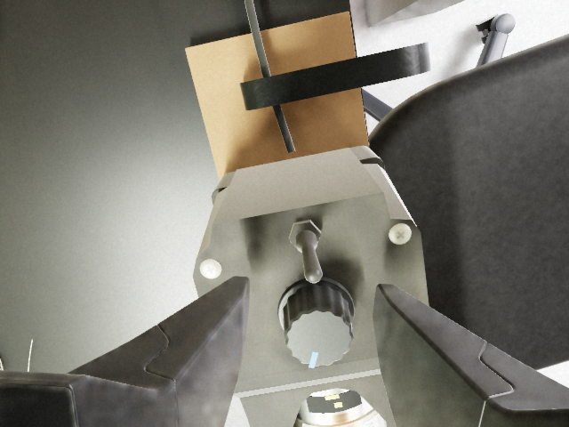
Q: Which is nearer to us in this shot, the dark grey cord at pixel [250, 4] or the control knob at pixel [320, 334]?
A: The control knob.
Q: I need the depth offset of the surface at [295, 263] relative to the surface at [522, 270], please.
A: -49.0 centimetres.
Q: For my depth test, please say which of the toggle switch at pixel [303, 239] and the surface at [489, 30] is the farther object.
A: The surface at [489, 30].
